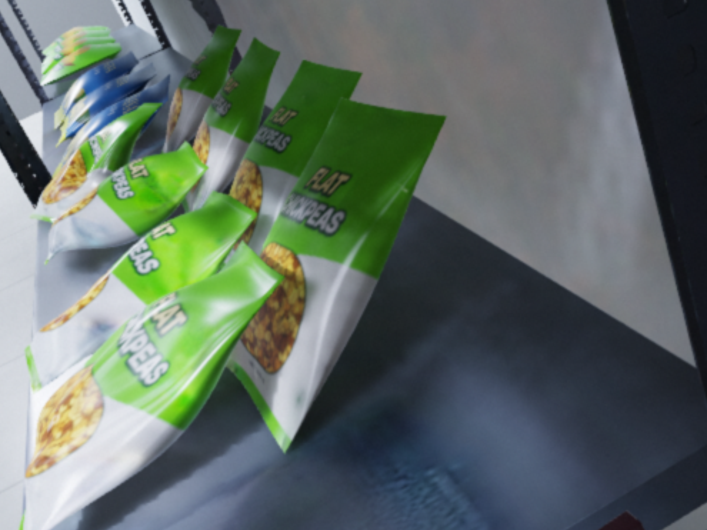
Depth ordering question: the point at (363,306) in front of the point at (319,137) relative to the camera? Write 1 for yes and 0 for no. Answer: 1
Compute the depth of the point at (213,322) in camera coordinates. (in cm) Number only. Answer: 52.7
The point at (192,329) and the point at (236,253): which is further from the camera? Answer: point at (236,253)
distance from camera to the point at (353,317) in cm? Number only. Answer: 53.4
At what distance from the camera does the point at (357,237) appear in cm? Number only. Answer: 52.7
What distance is there between the point at (236,253) and the point at (213,322) in cm? Number only. Answer: 12.3
